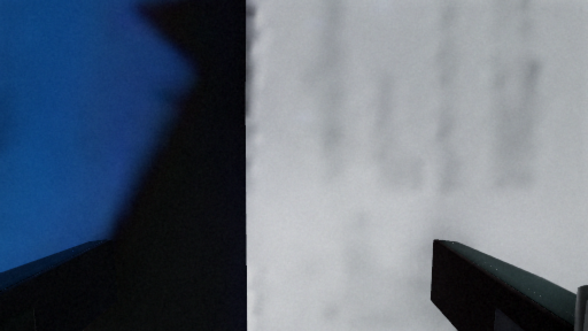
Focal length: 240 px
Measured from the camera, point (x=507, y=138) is 8.1 cm away.
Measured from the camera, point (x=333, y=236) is 8.3 cm away.
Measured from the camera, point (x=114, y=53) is 7.9 cm away.
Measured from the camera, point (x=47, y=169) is 8.4 cm away.
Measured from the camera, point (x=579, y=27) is 7.8 cm away.
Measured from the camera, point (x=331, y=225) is 8.3 cm away.
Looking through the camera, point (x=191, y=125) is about 8.3 cm away.
